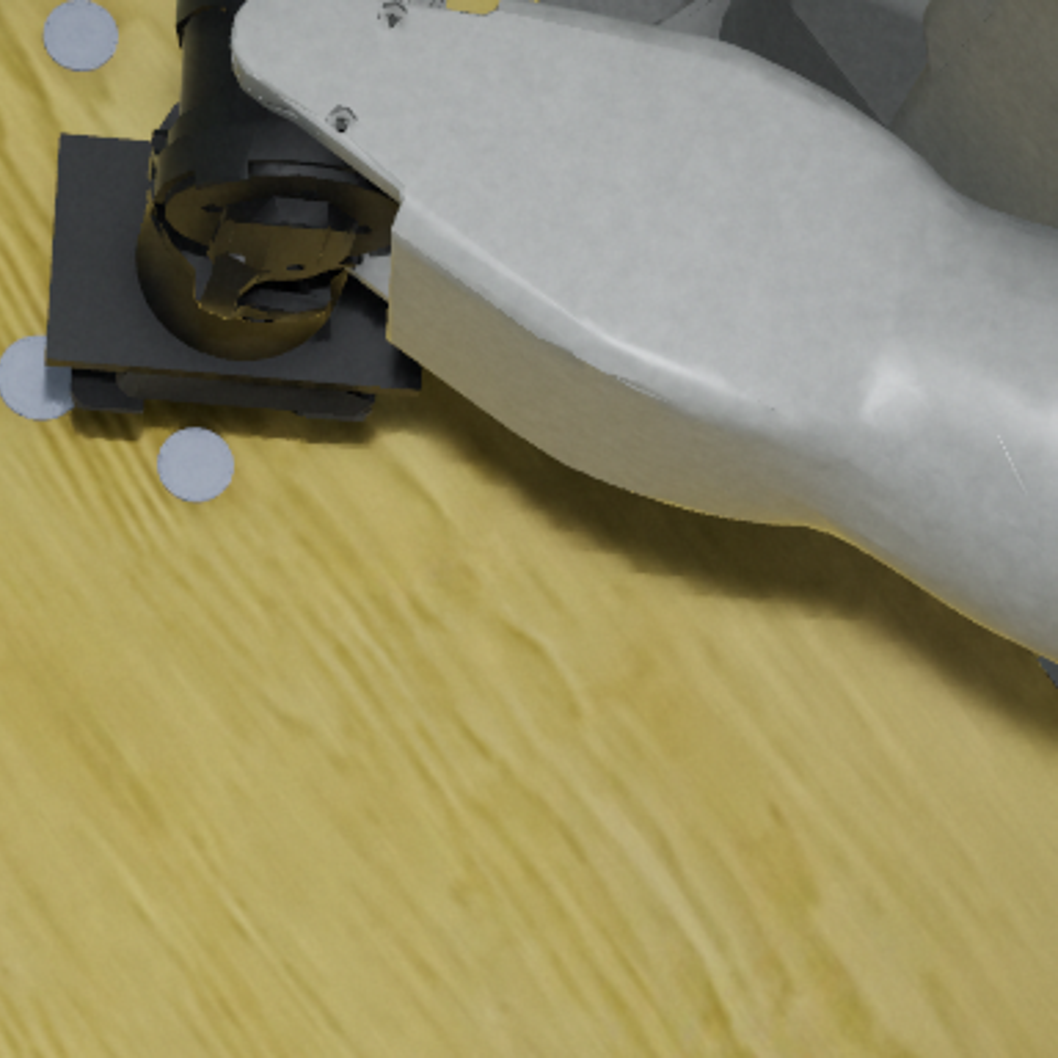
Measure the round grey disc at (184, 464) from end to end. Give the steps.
True size ≈ 2.2 cm
Edges: (157, 464), (234, 464)
Apparent size = 234 - 157 = 77 px
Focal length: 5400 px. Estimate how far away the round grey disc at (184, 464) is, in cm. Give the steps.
Distance = focal length · true size / apparent size = 5400 · 2.2 / 77 = 154.3 cm
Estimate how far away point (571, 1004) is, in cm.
152.9
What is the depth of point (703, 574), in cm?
157.1
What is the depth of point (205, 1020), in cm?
151.4
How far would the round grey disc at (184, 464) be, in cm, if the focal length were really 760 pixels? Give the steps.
Distance = focal length · true size / apparent size = 760 · 2.2 / 77 = 21.7 cm
